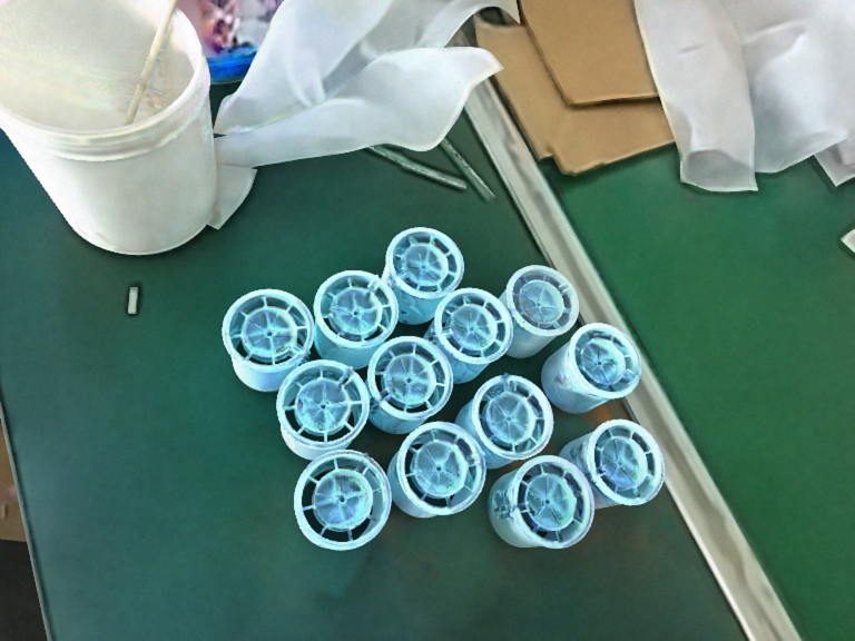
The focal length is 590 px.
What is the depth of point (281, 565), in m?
0.365
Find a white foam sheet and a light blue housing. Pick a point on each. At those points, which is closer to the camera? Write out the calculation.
White foam sheet: pixel (349, 101), depth: about 44.8 cm
Light blue housing: pixel (266, 338), depth: about 37.4 cm
Depths: 37.4 < 44.8
Closer: light blue housing
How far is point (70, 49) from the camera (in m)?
0.370
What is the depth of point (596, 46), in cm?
59.0
